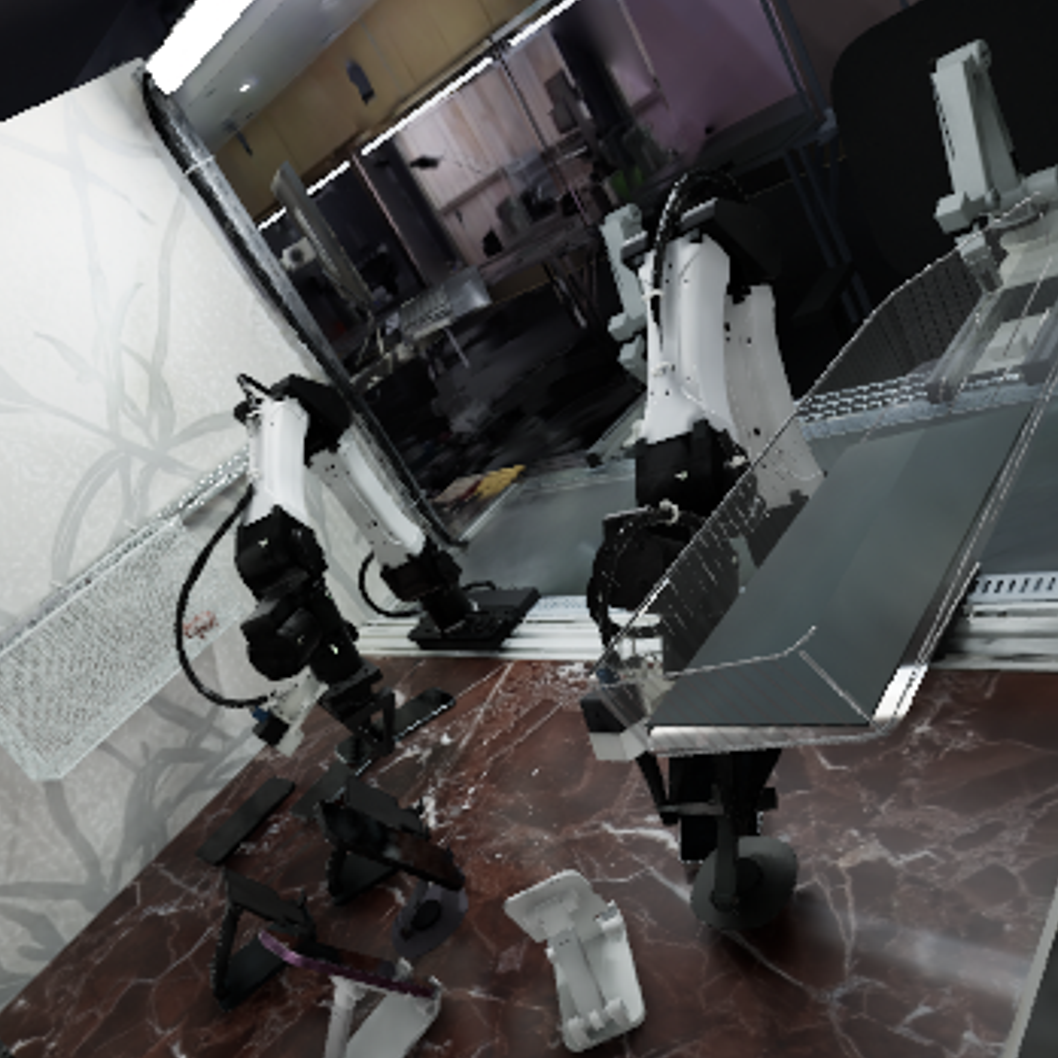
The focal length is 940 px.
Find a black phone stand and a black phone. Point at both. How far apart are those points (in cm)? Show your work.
Black phone stand: pixel (226, 980), depth ≈ 97.6 cm
Black phone: pixel (445, 871), depth ≈ 87.1 cm
Offset in the image plane ≈ 27.6 cm
Depth offset = 97.6 - 87.1 = 10.5 cm
Straight-line distance = √(offset in the image plane² + depth offset²) = √(27.6² + 10.5²) = 29.5 cm
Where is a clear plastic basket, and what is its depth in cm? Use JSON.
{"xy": [934, 366], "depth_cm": 56.3}
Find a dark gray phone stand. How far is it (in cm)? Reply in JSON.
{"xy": [746, 880], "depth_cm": 69.6}
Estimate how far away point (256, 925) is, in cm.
105.0
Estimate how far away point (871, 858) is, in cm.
69.9
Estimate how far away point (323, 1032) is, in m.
0.851
